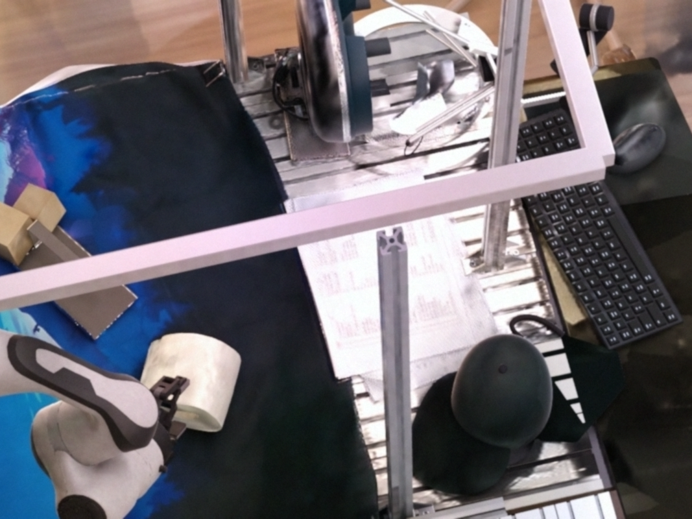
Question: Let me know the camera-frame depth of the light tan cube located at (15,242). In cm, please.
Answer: 445 cm

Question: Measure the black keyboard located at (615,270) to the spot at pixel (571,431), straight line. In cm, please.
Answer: 27 cm

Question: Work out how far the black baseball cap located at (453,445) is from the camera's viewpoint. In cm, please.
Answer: 433 cm

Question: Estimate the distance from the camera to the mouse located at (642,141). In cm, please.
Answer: 452 cm

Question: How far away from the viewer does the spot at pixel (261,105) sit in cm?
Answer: 459 cm

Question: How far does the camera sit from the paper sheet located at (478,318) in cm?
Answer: 443 cm

